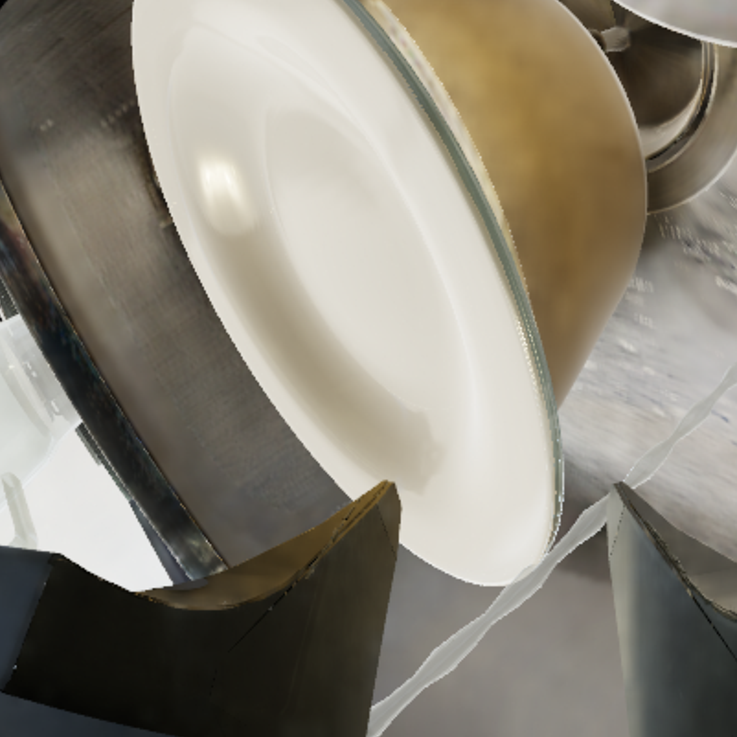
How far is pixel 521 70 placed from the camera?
127 mm

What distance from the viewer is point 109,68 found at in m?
0.275

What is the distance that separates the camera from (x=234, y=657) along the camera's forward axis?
7.0 cm

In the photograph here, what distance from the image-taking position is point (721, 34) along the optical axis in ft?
0.216

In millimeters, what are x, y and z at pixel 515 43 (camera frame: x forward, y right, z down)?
(129, 29, -73)

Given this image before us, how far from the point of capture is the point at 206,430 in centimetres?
34.6

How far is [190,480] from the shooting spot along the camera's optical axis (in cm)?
34.3

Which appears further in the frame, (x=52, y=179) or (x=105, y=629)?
(x=52, y=179)

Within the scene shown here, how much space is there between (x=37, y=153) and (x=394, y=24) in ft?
0.784

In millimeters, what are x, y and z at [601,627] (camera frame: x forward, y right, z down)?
(232, 92, 104)

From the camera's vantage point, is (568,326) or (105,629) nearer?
(105,629)

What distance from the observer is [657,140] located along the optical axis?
0.178 metres

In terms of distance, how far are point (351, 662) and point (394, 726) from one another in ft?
0.518

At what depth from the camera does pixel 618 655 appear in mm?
217

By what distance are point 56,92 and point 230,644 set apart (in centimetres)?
28.9

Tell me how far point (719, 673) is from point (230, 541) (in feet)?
1.019

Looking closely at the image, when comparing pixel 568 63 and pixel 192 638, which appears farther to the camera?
pixel 568 63
